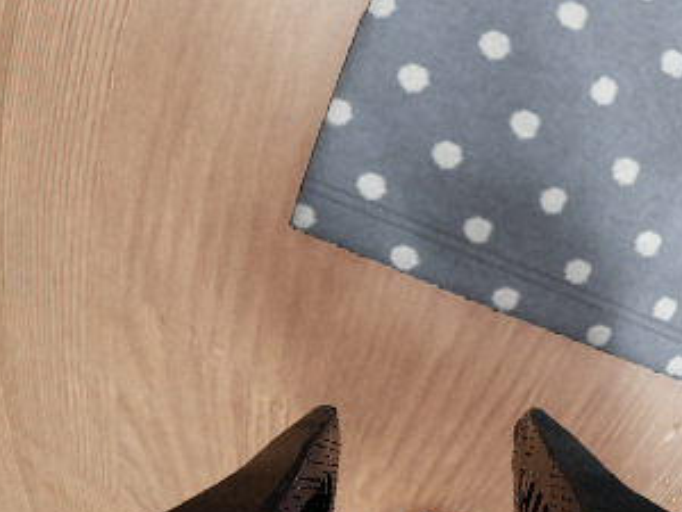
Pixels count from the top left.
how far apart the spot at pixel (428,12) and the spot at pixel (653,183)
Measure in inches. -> Looks like 3.4 in.
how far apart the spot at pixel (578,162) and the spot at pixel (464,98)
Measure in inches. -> Looks like 1.6 in.
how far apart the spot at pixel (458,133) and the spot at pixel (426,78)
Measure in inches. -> Looks like 0.7 in.
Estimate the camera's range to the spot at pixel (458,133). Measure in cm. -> About 14.7 cm from the camera.
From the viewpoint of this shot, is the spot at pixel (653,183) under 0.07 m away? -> no
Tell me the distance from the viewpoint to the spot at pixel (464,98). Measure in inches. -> Maybe 5.6 in.
